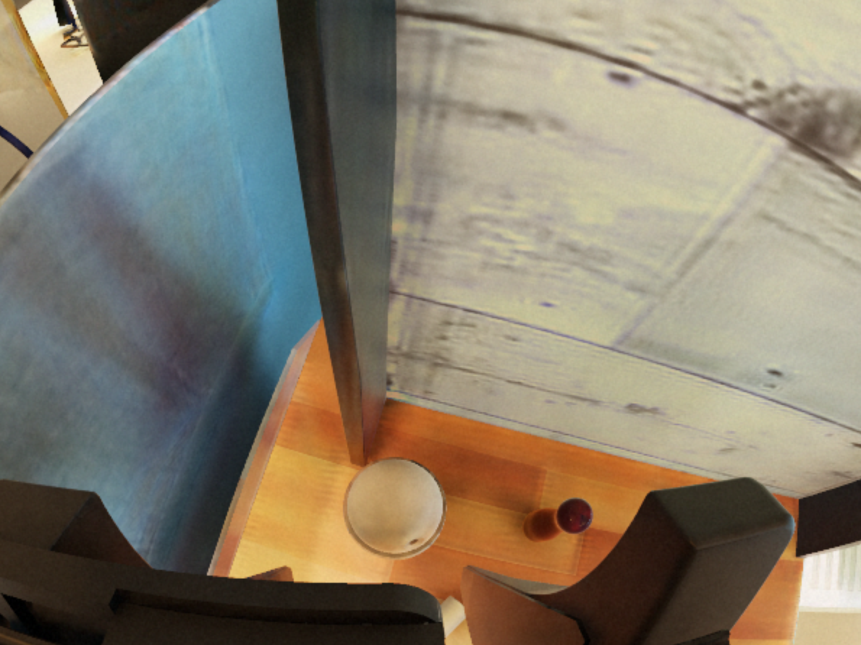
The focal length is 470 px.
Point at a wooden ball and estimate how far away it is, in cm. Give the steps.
Pixel: (408, 511)
Endpoints: (347, 506), (442, 506)
Apparent span = 442 - 347 = 95 px
Real span ≈ 4.1 cm
Depth = focal length · real span / apparent span = 470 · 4.1 / 95 = 20.3 cm
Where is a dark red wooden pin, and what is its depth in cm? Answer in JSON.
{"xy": [572, 519], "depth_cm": 19.2}
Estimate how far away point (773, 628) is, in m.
0.223
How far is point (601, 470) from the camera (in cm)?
27.2
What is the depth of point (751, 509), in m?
0.044
